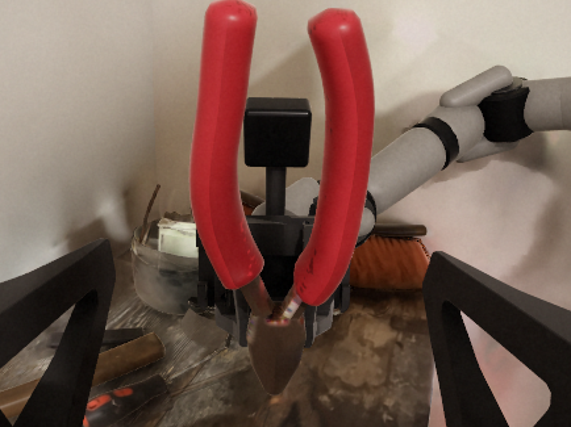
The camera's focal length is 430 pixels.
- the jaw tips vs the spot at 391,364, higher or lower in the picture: higher
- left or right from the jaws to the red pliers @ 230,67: left
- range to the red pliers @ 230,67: 119 mm
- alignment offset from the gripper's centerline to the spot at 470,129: 243 mm right, 97 mm down
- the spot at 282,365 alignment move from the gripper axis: 6 mm right, 92 mm down
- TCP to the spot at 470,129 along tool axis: 354 mm
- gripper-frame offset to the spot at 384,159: 123 mm right, 115 mm down, 306 mm forward
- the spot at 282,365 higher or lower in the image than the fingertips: lower
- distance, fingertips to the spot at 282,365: 98 mm
